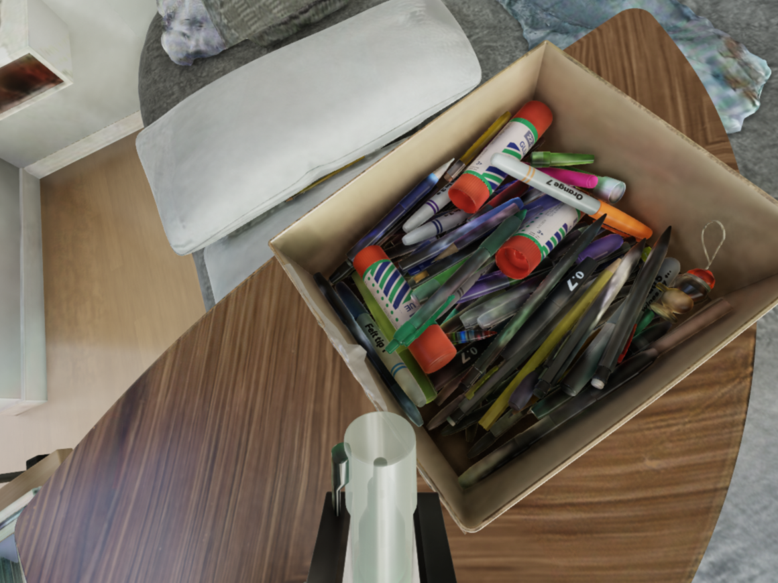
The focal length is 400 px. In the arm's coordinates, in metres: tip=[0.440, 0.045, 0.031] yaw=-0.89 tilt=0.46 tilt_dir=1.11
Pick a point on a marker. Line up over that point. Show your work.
Marker: at (517, 169)
Spot straight below the gripper: (386, 522)
Gap right in the picture ~ 0.067 m
Gap up in the picture ~ 0.178 m
Picture right, in the arm's axes = (cos(yaw), sin(yaw)) = (cos(-0.89), sin(-0.89)) = (0.629, -0.777)
Picture up, in the arm's axes = (-sin(yaw), cos(yaw)) = (0.777, 0.629)
Move = gap right * picture right + gap up * picture up = 0.067 * (0.629, -0.777) + 0.178 * (0.777, 0.629) = (0.180, 0.060) m
New position = tip + move = (0.440, 0.045) + (0.180, 0.060) = (0.620, 0.105) m
Distance to move = sqrt(0.180**2 + 0.060**2) = 0.190 m
Already lined up (within 0.02 m)? 0.190 >= 0.02, so no
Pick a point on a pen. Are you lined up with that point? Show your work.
Pen: at (422, 324)
Spot straight below the gripper: (386, 522)
Gap right in the picture ~ -0.001 m
Gap up in the picture ~ 0.075 m
Picture right, in the arm's axes = (cos(yaw), sin(yaw)) = (cos(-0.89), sin(-0.89)) = (0.629, -0.777)
Picture up, in the arm's axes = (-sin(yaw), cos(yaw)) = (0.777, 0.629)
Move = gap right * picture right + gap up * picture up = -0.001 * (0.629, -0.777) + 0.075 * (0.777, 0.629) = (0.058, 0.048) m
New position = tip + move = (0.440, 0.045) + (0.058, 0.048) = (0.498, 0.093) m
Distance to move = sqrt(0.058**2 + 0.048**2) = 0.075 m
Lined up (within 0.02 m)? 0.075 >= 0.02, so no
